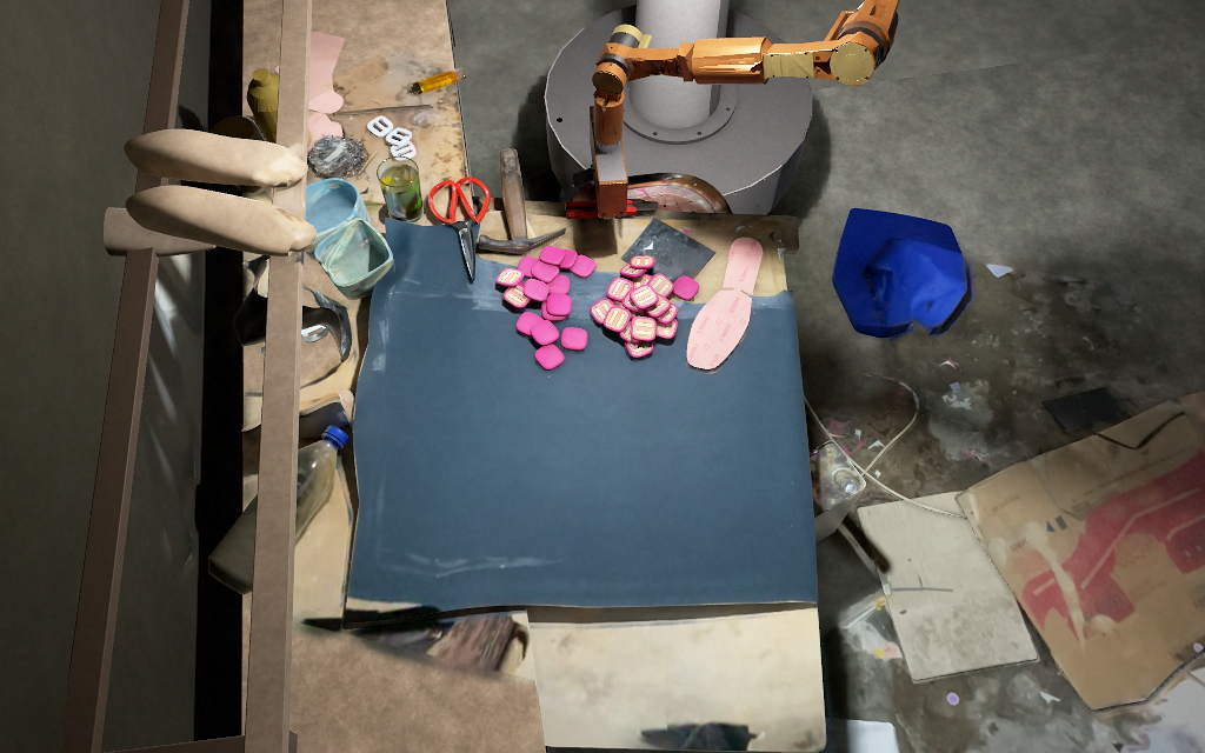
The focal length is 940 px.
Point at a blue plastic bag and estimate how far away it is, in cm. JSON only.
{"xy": [876, 262], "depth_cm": 205.5}
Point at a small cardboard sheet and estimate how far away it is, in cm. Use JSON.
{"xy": [940, 614], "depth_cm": 176.9}
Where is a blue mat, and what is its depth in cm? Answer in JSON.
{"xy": [578, 515], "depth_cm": 133.3}
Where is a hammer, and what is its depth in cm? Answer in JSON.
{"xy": [508, 159], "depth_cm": 158.2}
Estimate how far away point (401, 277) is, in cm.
148.8
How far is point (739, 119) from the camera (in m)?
1.884
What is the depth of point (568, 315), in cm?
148.7
